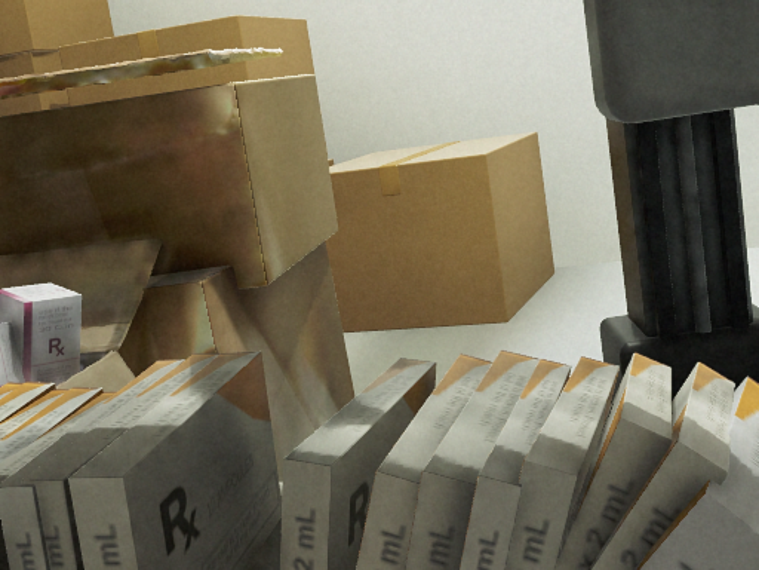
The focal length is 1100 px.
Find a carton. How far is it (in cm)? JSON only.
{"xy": [163, 159], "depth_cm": 136.6}
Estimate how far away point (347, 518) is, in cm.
39.7
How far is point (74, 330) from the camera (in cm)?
117.6
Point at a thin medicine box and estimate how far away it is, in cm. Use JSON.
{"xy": [211, 477], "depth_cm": 42.9}
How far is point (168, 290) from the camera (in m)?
1.299
